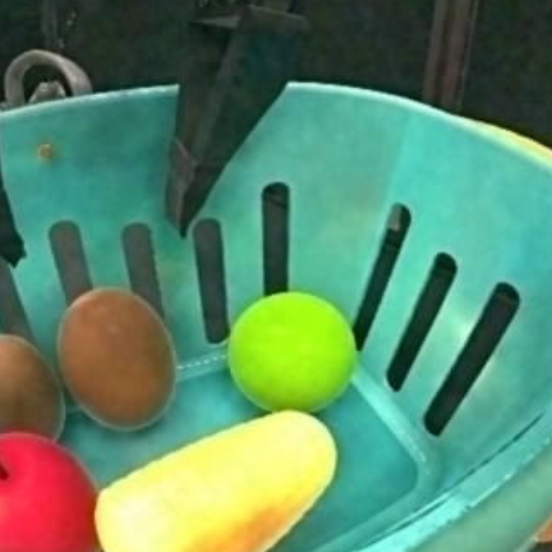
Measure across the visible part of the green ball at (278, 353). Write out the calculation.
True span ≈ 5.2 cm
Edge pixels: (229, 353), (355, 353)
Span in pixels = 355 − 229 = 126 px
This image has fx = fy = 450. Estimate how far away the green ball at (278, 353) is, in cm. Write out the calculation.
Distance = focal length × true span / span in pixels = 450 × 5.2 / 126 = 18.6 cm
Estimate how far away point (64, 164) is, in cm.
15.7
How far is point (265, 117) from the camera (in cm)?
19.3
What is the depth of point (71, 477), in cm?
10.9
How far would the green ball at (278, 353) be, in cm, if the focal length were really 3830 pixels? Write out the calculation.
Distance = focal length × true span / span in pixels = 3830 × 5.2 / 126 = 158.1 cm
